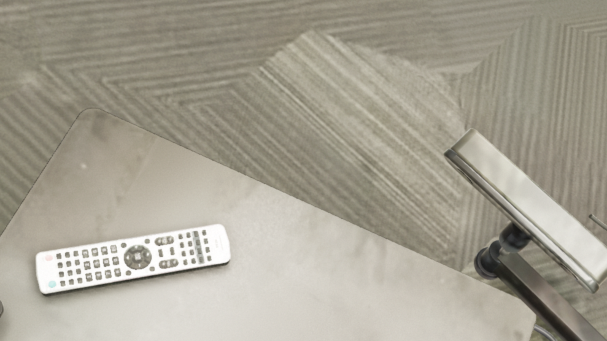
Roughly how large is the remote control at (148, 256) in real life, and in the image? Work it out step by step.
Actual size: about 20.5 cm
Edges: (36, 275), (229, 243)
Apparent size = sqrt((229 - 36)^2 + (275 - 243)^2) = 196 px
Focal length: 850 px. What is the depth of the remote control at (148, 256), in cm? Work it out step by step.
Depth = focal length * actual size / apparent size = 850 * 20.5 / 196 = 88.9 cm
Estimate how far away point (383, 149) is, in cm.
206.2
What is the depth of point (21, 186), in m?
1.81
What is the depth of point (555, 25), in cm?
233.8
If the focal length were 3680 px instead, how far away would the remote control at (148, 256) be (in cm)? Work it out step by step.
Depth = focal length * actual size / apparent size = 3680 * 20.5 / 196 = 384.9 cm
